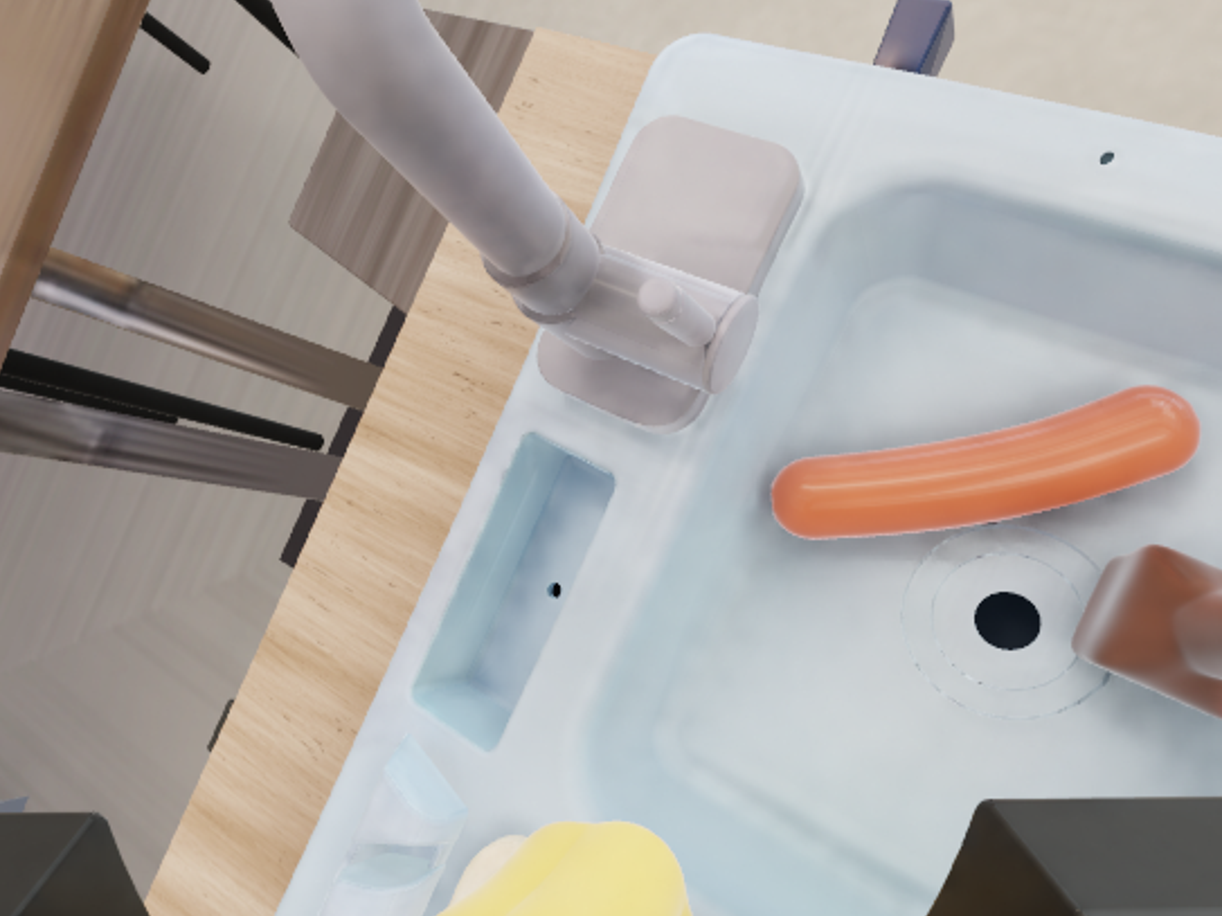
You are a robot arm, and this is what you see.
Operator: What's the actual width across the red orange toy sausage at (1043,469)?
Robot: 25 millimetres
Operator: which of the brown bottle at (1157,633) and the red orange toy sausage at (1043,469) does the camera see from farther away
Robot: the red orange toy sausage
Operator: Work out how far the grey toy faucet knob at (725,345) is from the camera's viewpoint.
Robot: 188 millimetres
